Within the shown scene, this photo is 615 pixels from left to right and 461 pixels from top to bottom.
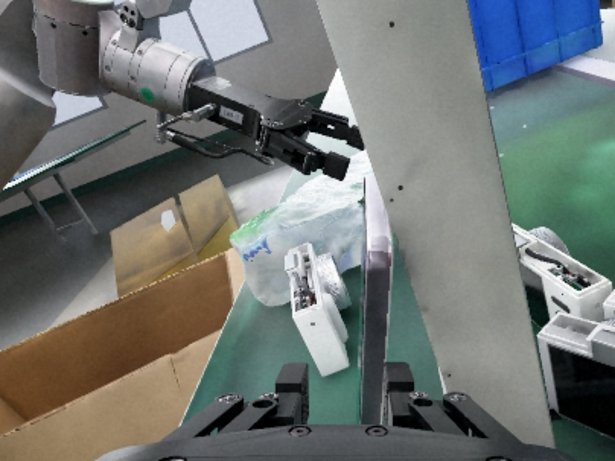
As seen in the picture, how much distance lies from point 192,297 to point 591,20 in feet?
3.108

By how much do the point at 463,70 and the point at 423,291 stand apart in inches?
2.90

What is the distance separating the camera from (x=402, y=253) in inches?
6.19

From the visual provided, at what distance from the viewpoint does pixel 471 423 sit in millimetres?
103

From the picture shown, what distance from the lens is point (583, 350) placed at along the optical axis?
0.688 ft

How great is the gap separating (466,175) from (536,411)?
0.110 m

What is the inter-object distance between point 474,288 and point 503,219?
0.090 feet

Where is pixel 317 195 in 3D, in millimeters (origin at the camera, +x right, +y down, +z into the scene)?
(14, -38, 535)

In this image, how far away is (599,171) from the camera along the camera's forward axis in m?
0.484

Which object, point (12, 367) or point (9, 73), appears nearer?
point (9, 73)

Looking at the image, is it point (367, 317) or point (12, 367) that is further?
point (12, 367)

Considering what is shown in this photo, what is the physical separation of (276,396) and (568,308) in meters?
0.208

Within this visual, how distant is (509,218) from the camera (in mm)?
147

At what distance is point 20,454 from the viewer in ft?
1.885

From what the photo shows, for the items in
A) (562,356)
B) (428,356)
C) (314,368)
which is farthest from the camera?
(314,368)

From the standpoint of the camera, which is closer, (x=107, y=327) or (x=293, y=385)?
(x=293, y=385)

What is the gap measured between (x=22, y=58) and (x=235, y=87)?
200 millimetres

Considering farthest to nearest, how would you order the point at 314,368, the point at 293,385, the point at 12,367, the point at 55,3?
1. the point at 12,367
2. the point at 55,3
3. the point at 314,368
4. the point at 293,385

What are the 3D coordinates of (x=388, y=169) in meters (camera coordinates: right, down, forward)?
(0.026, -0.019, 0.145)

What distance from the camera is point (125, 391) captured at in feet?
1.988

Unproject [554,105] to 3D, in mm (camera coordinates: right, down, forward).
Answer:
(406, -202, 737)

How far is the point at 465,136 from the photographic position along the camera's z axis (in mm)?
138

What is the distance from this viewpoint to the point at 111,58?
0.417 meters
